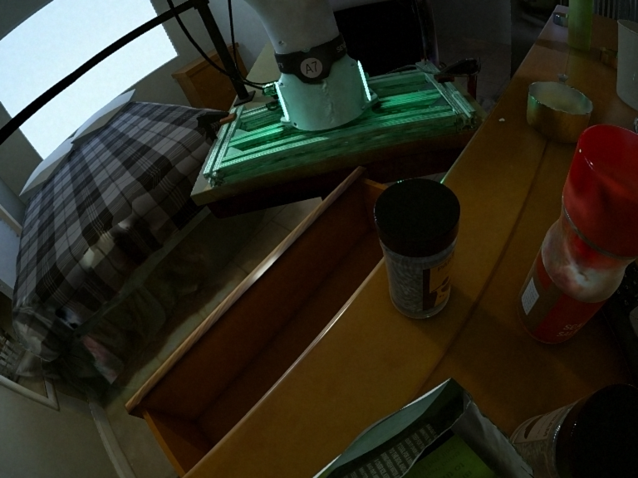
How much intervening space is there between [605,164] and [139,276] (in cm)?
137.8

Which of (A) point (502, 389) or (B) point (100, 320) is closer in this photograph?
(A) point (502, 389)

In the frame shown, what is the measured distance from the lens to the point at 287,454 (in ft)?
0.547

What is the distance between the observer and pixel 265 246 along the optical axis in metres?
1.549

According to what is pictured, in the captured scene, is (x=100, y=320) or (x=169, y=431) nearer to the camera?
(x=169, y=431)

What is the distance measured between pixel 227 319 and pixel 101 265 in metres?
0.892

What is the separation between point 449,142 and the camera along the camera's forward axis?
1.621 ft

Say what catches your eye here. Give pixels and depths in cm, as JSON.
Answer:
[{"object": "green bottle", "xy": [576, 17], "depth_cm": 35.5}, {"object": "red capped bottle", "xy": [561, 270], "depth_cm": 11.8}, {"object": "round metal container", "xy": [569, 124], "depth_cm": 24.2}]

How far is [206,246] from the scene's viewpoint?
4.508 feet

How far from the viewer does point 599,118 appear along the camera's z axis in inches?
10.66

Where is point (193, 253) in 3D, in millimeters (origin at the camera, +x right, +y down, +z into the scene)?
(-574, 66, 1332)

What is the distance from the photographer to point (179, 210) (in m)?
1.142

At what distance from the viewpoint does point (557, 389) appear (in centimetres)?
13.9

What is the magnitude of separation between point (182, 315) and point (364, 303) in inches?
56.23

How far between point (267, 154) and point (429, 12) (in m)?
0.490

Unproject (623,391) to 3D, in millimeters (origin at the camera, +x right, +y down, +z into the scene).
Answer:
(114, 57, 65)

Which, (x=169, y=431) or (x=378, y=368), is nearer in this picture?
(x=378, y=368)

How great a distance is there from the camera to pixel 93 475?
0.717 m
